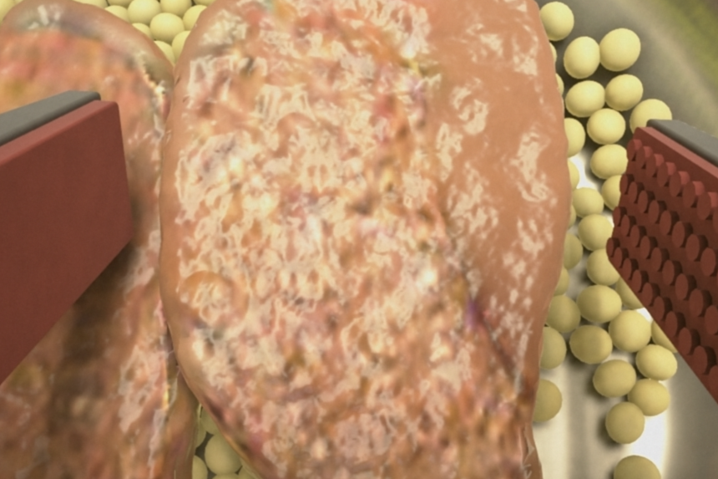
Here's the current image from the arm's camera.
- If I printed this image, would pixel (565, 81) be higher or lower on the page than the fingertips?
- Higher.
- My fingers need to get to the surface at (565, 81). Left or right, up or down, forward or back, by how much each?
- 4.0cm to the right, then 0.8cm up, then 3.5cm forward.
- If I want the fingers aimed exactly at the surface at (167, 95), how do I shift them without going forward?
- 3.7cm to the left, then 0.9cm up.
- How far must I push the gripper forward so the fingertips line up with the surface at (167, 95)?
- Roughly 1.5cm.
